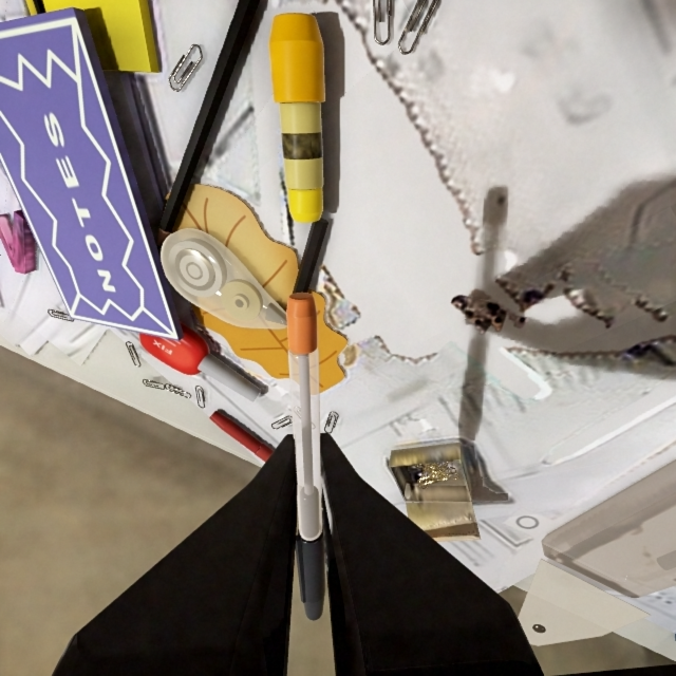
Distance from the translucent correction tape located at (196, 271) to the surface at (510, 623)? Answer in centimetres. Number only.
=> 19.9
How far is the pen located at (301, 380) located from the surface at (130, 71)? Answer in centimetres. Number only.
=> 17.3
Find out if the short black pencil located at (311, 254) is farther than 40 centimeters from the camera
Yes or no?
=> no
